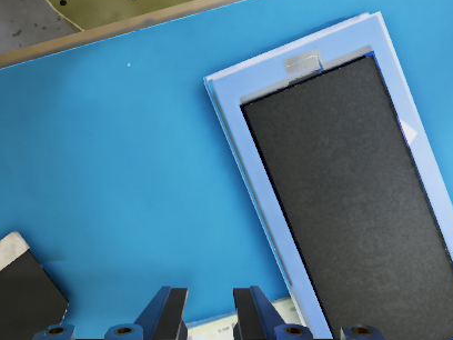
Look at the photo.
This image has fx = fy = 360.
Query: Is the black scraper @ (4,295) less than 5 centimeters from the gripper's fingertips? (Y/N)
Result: N
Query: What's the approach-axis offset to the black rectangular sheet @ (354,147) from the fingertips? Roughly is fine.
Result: Around 4 centimeters
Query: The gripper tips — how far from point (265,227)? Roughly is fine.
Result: Around 6 centimeters
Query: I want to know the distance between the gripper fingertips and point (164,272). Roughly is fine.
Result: Around 6 centimeters
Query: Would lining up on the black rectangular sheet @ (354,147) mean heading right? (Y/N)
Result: Y
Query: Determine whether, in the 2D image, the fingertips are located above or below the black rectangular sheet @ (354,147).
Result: Below
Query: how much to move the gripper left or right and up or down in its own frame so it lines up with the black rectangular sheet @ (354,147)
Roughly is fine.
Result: Right by 8 centimeters, up by 8 centimeters
